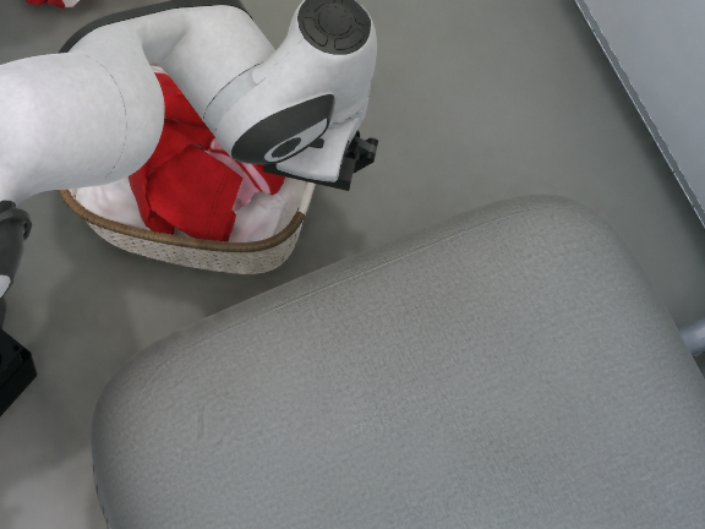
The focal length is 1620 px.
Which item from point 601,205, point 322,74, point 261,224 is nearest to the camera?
point 322,74

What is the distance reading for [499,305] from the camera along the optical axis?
5.204ft

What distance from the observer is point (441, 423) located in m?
1.532

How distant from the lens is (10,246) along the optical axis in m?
1.225

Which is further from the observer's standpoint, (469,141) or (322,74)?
(469,141)

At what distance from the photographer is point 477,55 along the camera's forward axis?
2.078m

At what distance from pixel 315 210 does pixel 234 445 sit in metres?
0.524

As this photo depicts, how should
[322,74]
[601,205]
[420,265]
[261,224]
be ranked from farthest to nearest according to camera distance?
[601,205] > [261,224] > [420,265] > [322,74]

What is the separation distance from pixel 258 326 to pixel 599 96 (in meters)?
0.696

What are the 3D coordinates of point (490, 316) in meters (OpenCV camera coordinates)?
(0.134, 0.051, 1.580)

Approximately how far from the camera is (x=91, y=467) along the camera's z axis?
185.1cm

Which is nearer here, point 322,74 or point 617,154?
point 322,74

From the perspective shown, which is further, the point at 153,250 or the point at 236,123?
the point at 153,250

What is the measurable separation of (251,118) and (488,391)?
1.127 feet

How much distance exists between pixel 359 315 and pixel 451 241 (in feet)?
0.422

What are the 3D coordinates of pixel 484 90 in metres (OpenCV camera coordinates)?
(0.167, -0.221, 2.062)

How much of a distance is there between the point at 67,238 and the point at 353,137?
0.466 metres

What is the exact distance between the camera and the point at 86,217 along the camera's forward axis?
70.48 inches

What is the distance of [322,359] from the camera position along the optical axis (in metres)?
1.555

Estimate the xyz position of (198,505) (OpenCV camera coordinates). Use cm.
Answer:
(-14.3, 22.4, 150.8)

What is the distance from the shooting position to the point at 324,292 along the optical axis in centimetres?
160.3

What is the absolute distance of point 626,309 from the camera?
161.1 centimetres

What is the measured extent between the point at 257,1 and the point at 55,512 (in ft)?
2.284
